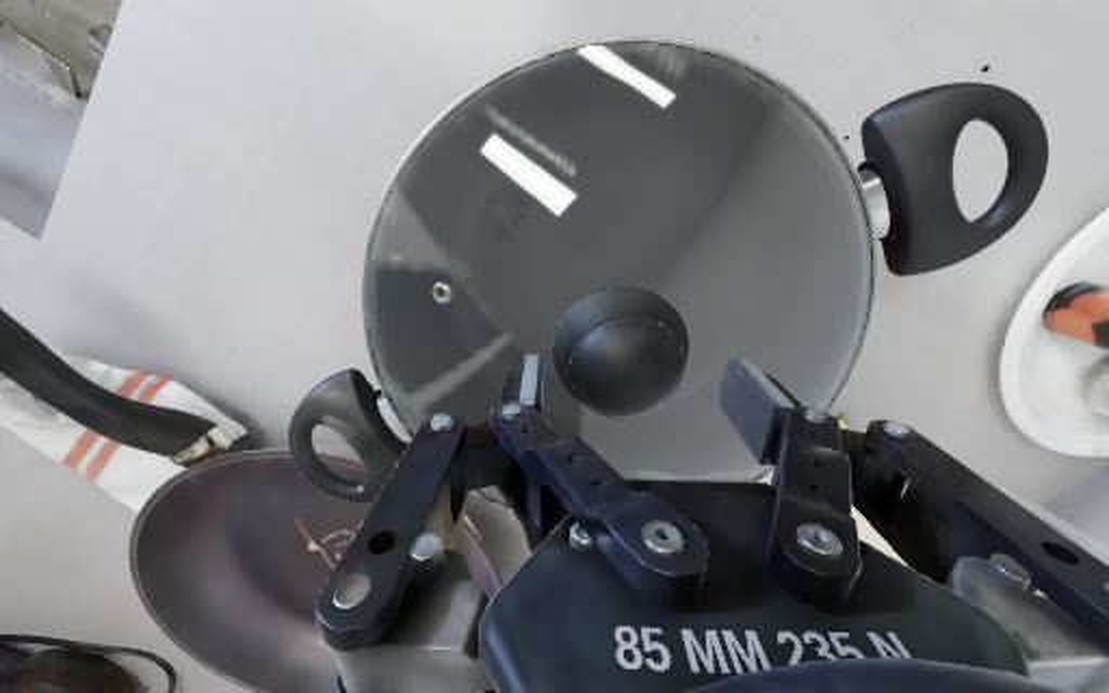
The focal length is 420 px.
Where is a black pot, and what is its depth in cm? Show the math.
Position in the image: (932, 124)
Edge pixels: (928, 86), (983, 250)
Apparent span = sqrt((983 - 928)**2 + (250 - 86)**2) = 173 px
True span ~ 7.8 cm
Depth = focal length * true span / apparent span = 420 * 7.8 / 173 = 18.9 cm
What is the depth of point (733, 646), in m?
0.062
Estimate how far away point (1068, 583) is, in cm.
7.1
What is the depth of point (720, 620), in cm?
6.6
